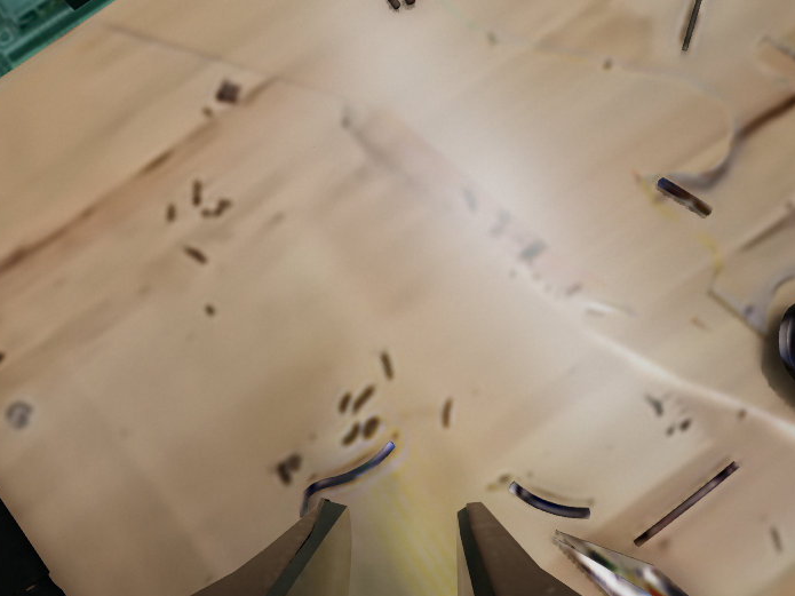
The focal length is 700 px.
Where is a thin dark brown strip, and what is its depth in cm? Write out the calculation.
Pixel: (720, 477)
Edges: (636, 544), (737, 464)
Size in pixels = sqrt((737 - 636)^2 + (544 - 464)^2) = 129 px
Actual size ≈ 3.5 cm
Distance from the camera = focal length * actual size / size in pixels = 700 * 3.5 / 129 = 19.0 cm
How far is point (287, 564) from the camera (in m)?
0.087
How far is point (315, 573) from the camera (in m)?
0.088
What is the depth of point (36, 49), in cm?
73.4
